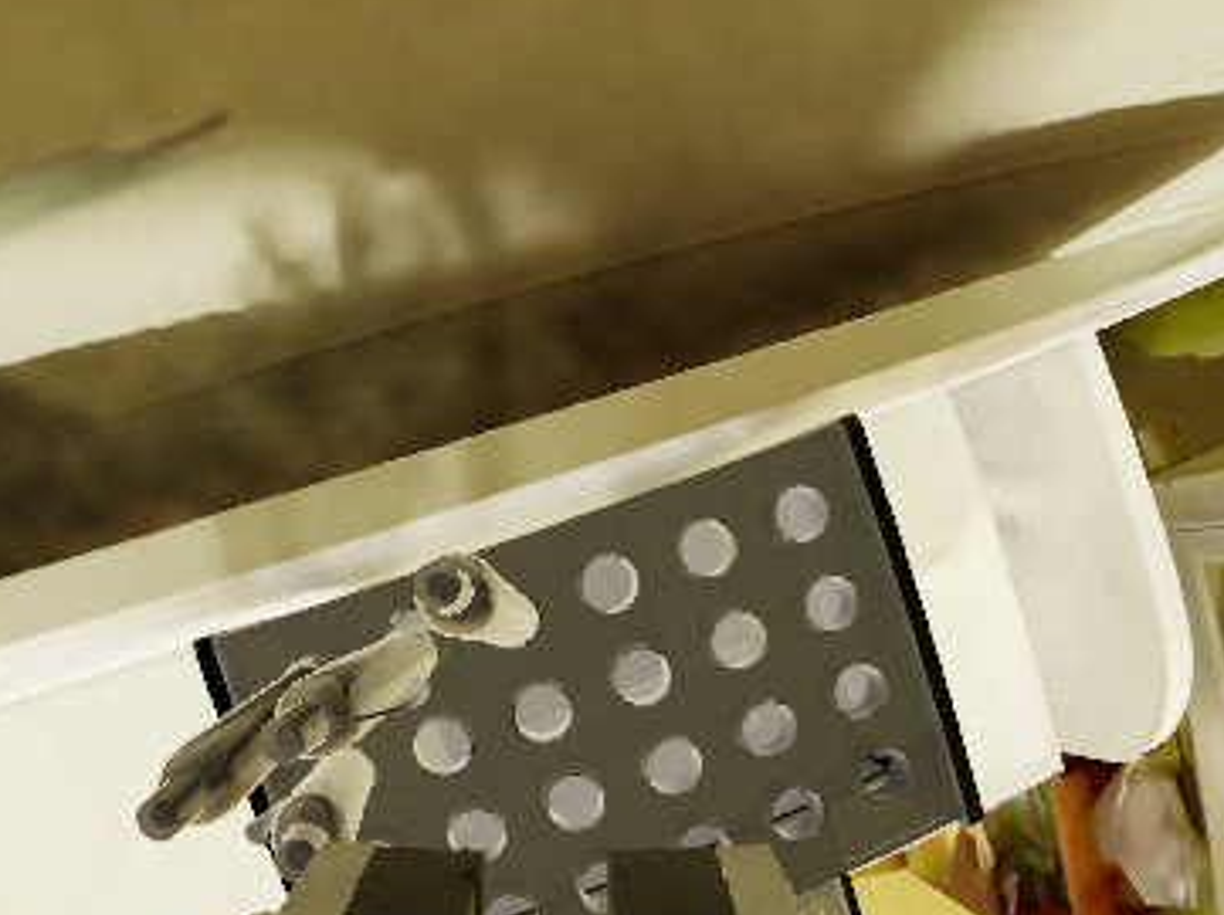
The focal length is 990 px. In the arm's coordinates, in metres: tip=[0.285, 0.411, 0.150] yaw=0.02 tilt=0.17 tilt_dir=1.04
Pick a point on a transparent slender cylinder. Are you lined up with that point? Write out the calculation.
Transparent slender cylinder: at (456, 594)
Where the gripper would land: (517, 740)
Error right in the picture: about -0.009 m
Error up in the picture: about 0.030 m
Picture right, in the arm's axes = (cos(yaw), sin(yaw)) = (cos(0.02), sin(0.02)) = (1.000, 0.020)
Picture up, in the arm's axes = (-sin(yaw), cos(yaw)) = (-0.020, 1.000)
Move = error right * picture right + error up * picture up = -0.009 * (1.000, 0.020) + 0.030 * (-0.020, 1.000) = (-0.010, 0.030) m
New position = tip + move = (0.285, 0.411) + (-0.010, 0.030) = (0.275, 0.441) m
Distance to move = sqrt((-0.010)^2 + 0.030^2) = 0.032 m
Lined up (within 0.02 m)? 0.032 >= 0.02, so no
